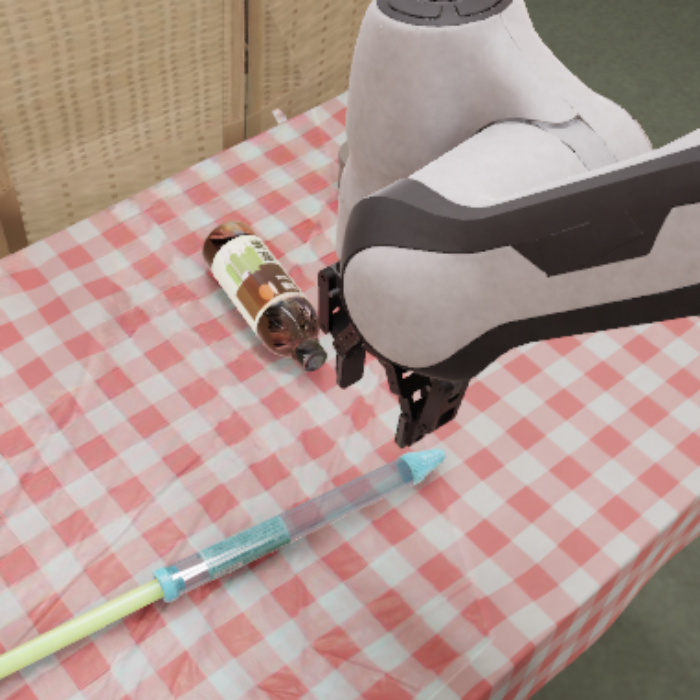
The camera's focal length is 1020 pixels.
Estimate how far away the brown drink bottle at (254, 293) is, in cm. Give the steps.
Actual size ≈ 6.2 cm
Opposite edges: (237, 307), (284, 271)
Size in the image = sqrt((284 - 237)^2 + (307 - 271)^2) = 59 px
Distance from the camera = focal length * actual size / size in the image = 1020 * 6.2 / 59 = 107.2 cm
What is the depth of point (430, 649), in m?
0.884
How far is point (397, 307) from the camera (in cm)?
46.7
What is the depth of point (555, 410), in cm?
105.3
